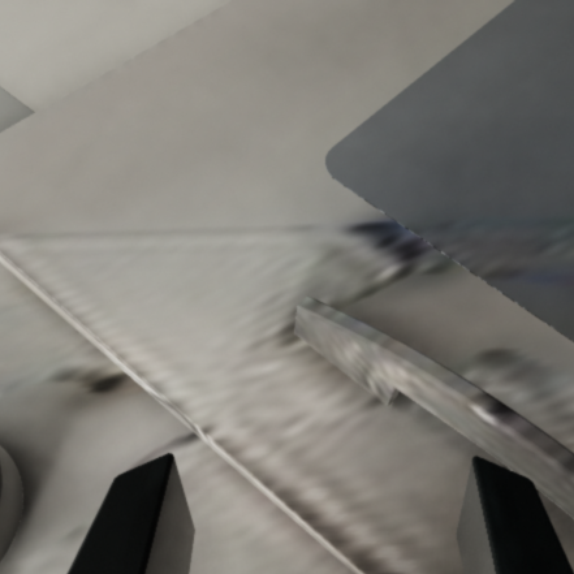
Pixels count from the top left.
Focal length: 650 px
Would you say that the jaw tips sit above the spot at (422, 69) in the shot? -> No
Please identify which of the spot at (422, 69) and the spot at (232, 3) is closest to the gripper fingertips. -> The spot at (422, 69)
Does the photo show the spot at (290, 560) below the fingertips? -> Yes
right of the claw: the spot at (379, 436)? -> Yes
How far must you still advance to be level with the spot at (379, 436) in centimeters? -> ~2.9 cm
